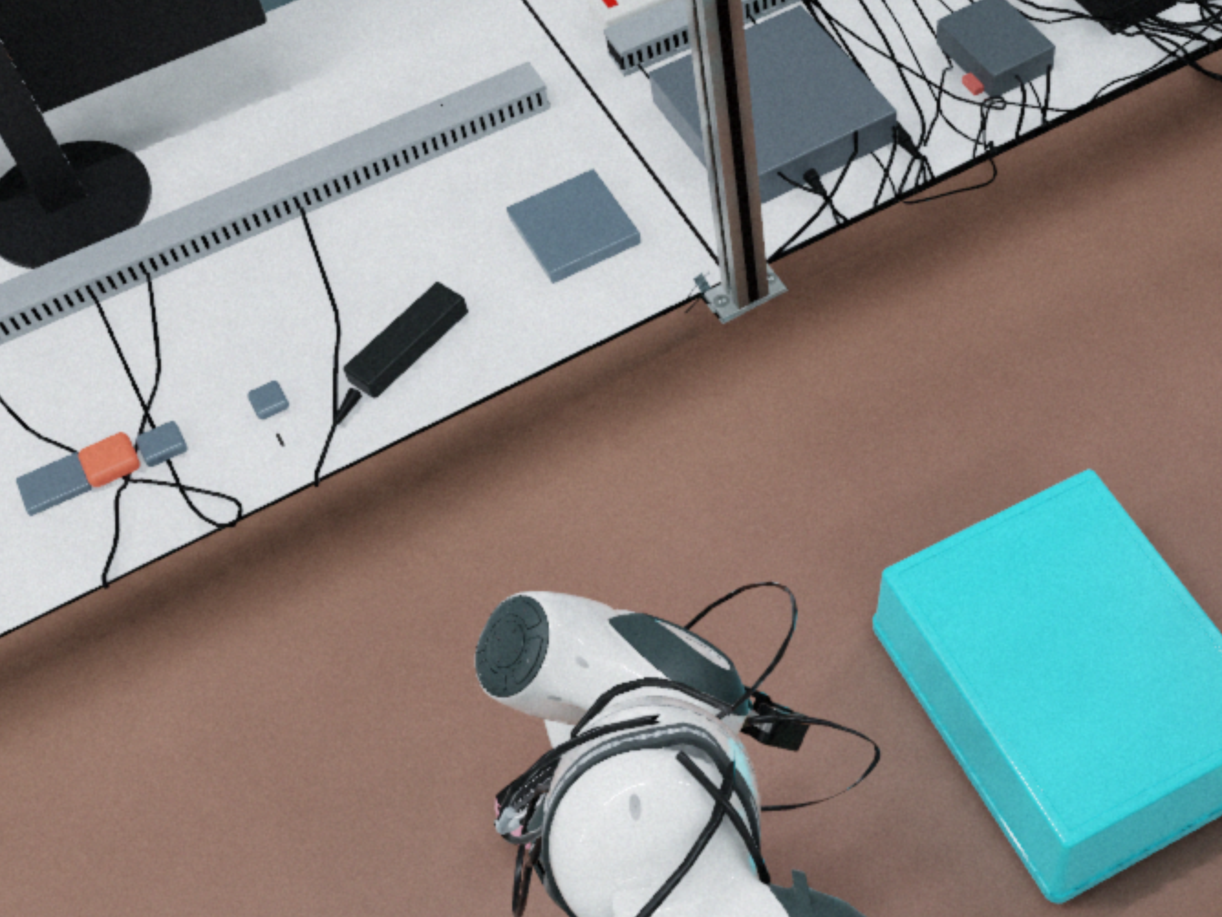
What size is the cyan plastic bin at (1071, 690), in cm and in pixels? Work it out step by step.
Real span ≈ 32.9 cm
Opposite edges: (981, 521), (1184, 836)
Span in pixels = √((1184 − 981)² + (836 − 521)²) = 375 px
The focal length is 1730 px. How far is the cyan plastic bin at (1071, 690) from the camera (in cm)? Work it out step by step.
Distance from the camera = focal length × real span / span in pixels = 1730 × 32.9 / 375 = 151.8 cm
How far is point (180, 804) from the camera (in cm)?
160.3
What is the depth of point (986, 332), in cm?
185.5
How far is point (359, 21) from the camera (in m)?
2.216
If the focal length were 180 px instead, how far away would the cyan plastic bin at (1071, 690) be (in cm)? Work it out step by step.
Distance from the camera = focal length × real span / span in pixels = 180 × 32.9 / 375 = 15.8 cm
